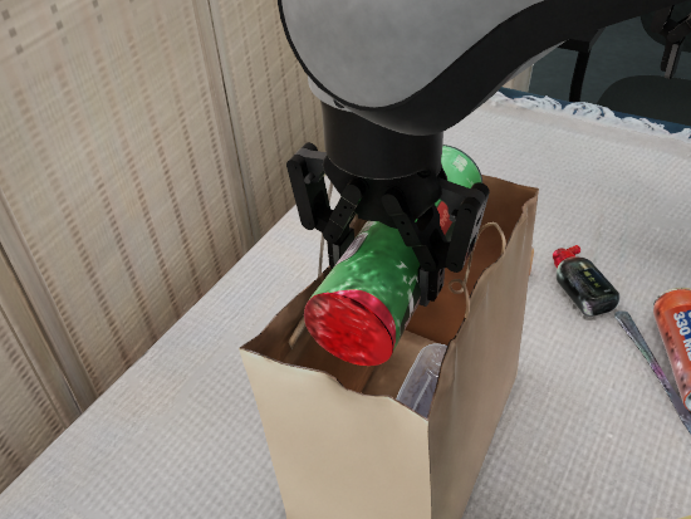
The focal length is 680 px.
Tell me if the silver knife at x=625, y=324 is nearer to the camera than 80 in. Answer yes or no. yes
depth of the black bottle at x=587, y=285
(Unit: inches) 33.6
How far away from the viewer does the green chips canister at x=352, y=294 sit? (Unit: inches) 17.5
What's the camera's distance to point x=576, y=152? (Unit: inches) 44.7
